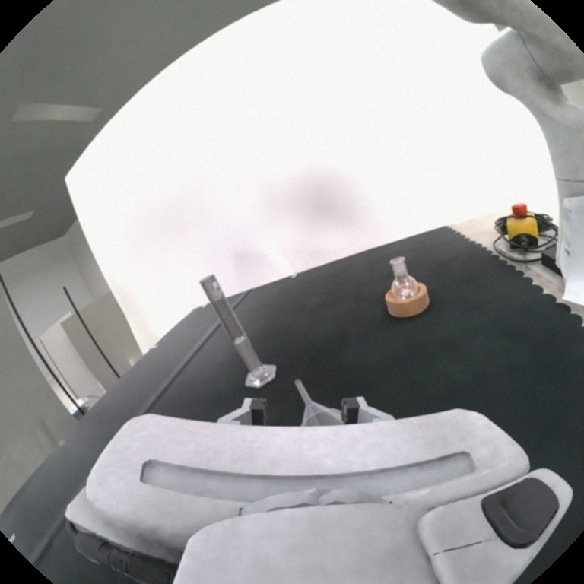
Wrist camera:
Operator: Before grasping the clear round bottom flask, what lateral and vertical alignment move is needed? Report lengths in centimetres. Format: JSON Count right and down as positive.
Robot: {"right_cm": 18.7, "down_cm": -7.4}
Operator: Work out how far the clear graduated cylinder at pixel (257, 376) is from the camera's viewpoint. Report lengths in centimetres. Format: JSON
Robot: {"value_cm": 42.7}
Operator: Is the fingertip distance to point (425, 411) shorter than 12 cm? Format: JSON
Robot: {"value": false}
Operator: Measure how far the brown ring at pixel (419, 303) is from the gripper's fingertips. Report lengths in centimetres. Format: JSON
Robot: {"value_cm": 32.3}
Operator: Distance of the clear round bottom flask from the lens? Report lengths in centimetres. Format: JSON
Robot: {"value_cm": 42.1}
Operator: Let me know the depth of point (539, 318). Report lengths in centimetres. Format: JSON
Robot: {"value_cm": 24.9}
